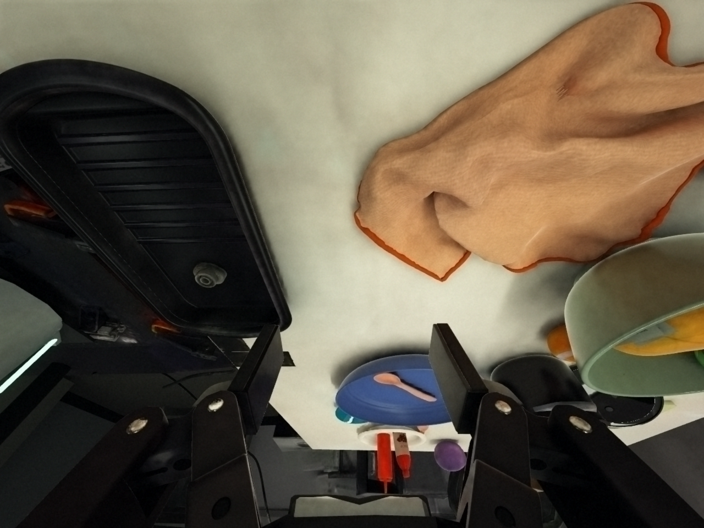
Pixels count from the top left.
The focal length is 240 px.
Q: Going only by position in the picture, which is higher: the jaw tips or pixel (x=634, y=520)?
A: The jaw tips.
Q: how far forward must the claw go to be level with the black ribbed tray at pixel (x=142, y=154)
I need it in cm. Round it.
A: Roughly 9 centimetres.
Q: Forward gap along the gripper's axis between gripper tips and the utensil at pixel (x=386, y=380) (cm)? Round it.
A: Roughly 20 centimetres.
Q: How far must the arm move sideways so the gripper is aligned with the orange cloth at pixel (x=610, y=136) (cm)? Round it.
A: 15 centimetres to the right.
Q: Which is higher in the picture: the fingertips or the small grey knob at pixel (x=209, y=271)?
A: The small grey knob at pixel (x=209, y=271).
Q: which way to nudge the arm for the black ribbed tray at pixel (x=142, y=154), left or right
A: Left.
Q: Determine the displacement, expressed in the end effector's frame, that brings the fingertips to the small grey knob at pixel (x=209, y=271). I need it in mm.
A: 143 millimetres to the left, 11 millimetres down and 113 millimetres forward.
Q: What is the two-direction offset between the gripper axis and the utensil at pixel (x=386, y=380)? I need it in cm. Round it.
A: 6 centimetres to the right and 24 centimetres down.
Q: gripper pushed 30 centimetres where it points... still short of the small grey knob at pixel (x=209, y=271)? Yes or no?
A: No.
